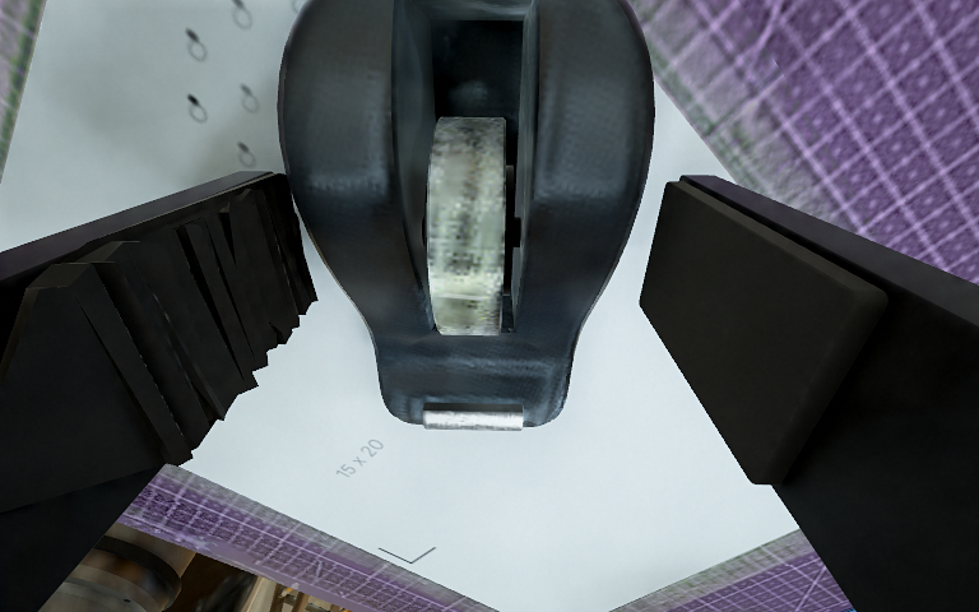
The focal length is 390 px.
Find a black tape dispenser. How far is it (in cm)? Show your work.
Pixel: (476, 152)
Edges: (299, 215), (637, 215)
Span in pixels = 637 − 299 = 338 px
Physical span ≈ 5.2 cm
Distance from the camera = focal length × physical span / span in pixels = 390 × 5.2 / 338 = 6.0 cm
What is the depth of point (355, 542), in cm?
18.5
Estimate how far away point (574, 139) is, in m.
0.054
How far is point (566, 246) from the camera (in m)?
0.064
